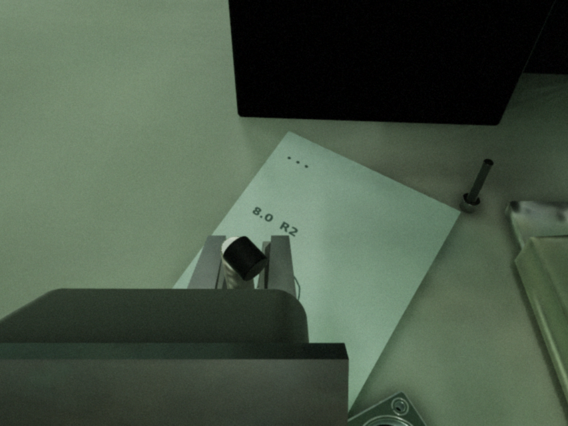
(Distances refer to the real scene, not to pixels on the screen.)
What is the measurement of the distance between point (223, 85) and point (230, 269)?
1.066 ft

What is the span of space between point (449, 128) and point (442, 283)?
0.474ft

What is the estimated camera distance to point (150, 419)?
24 mm

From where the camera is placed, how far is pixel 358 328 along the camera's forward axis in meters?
0.246

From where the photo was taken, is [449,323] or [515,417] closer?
[515,417]

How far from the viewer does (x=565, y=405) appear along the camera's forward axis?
0.226 m

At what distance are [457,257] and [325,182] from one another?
9.5 centimetres

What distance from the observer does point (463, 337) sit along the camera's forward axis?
0.248m

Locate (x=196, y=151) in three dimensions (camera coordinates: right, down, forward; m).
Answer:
(-0.062, -0.043, 0.338)

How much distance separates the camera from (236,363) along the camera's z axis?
0.024 m

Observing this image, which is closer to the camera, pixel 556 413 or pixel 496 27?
pixel 556 413

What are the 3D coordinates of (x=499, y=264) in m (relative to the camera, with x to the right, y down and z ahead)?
(0.127, 0.030, 0.279)

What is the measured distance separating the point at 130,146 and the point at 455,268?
232 mm

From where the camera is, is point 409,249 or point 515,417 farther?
point 409,249

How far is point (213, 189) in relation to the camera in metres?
0.314

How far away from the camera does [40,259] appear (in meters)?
0.274

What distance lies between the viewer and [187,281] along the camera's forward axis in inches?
10.35
